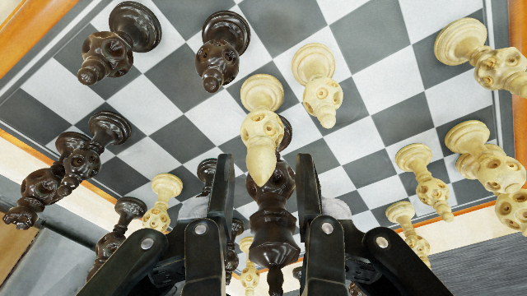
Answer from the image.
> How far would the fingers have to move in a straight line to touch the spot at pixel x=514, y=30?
approx. 17.6 cm
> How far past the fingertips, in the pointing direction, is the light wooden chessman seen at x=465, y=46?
approx. 5.8 cm
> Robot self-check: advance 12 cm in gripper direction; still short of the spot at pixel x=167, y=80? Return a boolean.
false
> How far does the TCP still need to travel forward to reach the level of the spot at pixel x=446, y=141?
approx. 7.1 cm
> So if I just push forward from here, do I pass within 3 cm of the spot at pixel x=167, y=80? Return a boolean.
false
